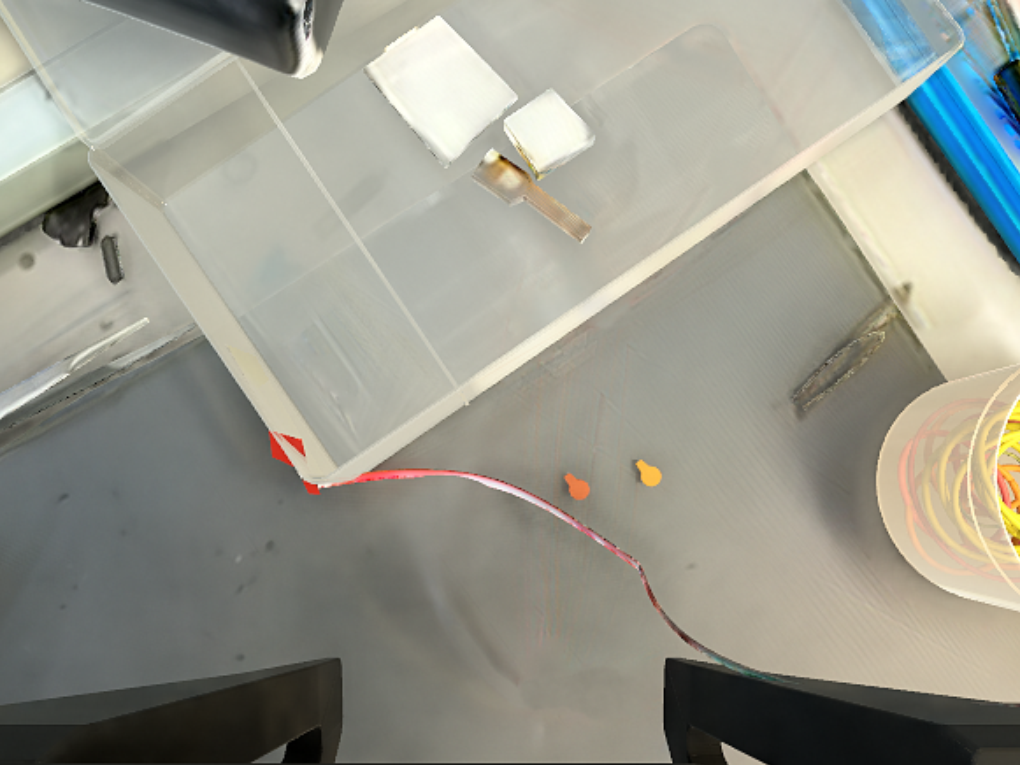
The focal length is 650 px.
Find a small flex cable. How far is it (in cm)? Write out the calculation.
Location: (495, 172)
Edge pixels: (480, 163), (586, 236)
Size in pixels = sqrt((586 - 480)^2 + (236 - 163)^2) = 129 px
Real size ≈ 3.7 cm
Depth = focal length * real size / size in pixels = 650 * 3.7 / 129 = 18.6 cm
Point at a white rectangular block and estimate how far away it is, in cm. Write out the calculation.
Location: (429, 79)
Edge pixels: (403, 40), (482, 133)
Size in pixels = sqrt((482 - 403)^2 + (133 - 40)^2) = 122 px
Real size ≈ 3.7 cm
Depth = focal length * real size / size in pixels = 650 * 3.7 / 122 = 19.7 cm
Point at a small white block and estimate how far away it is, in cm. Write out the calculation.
Location: (550, 139)
Edge pixels: (518, 152), (575, 113)
Size in pixels = sqrt((575 - 518)^2 + (152 - 113)^2) = 69 px
Real size ≈ 1.9 cm
Depth = focal length * real size / size in pixels = 650 * 1.9 / 69 = 17.9 cm
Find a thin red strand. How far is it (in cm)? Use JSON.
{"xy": [564, 516], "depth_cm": 17.0}
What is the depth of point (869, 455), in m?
0.187
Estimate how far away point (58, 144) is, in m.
0.179
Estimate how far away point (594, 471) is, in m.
0.188
